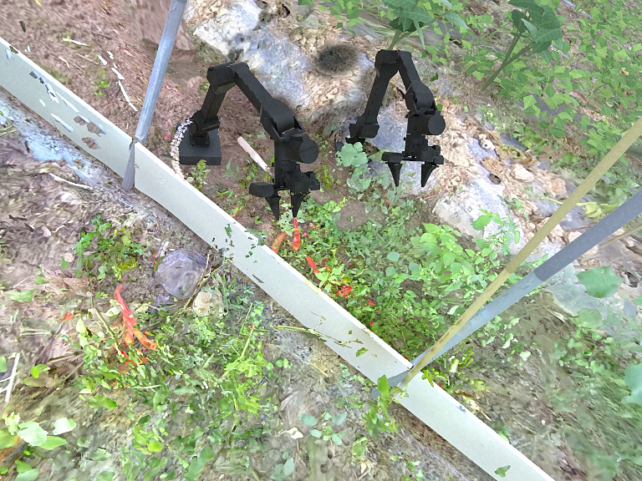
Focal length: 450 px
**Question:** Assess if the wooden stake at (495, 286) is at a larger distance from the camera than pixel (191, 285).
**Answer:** No

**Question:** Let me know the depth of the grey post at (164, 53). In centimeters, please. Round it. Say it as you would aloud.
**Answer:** One hundred nine centimetres

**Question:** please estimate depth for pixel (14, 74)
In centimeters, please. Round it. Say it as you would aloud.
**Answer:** One hundred thirty-seven centimetres

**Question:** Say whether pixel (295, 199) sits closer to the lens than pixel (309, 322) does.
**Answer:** Yes

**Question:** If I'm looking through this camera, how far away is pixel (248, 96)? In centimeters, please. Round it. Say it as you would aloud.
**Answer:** One hundred fourteen centimetres

